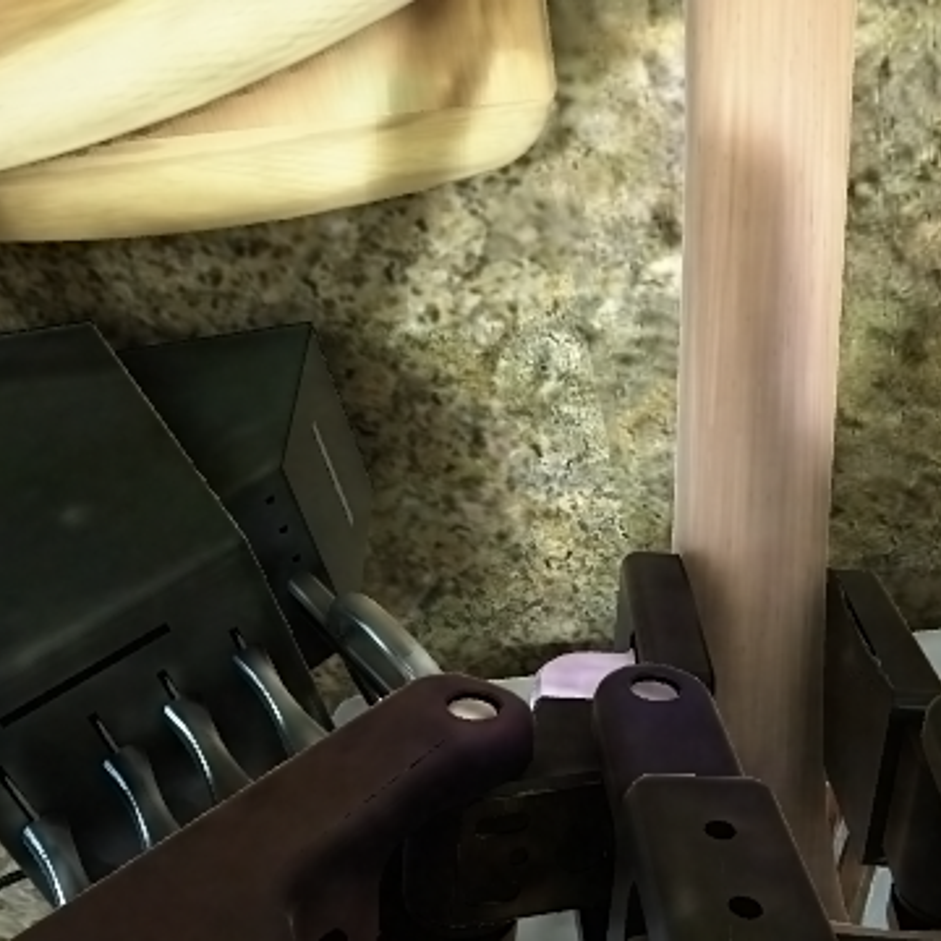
(1) What direction, left or right, puts the gripper in line with the knife at pixel 58,871?
Solution: Left
(2) What's the approach-axis offset to the knife at pixel 58,871 from the fingertips?
Solution: 0.174 m
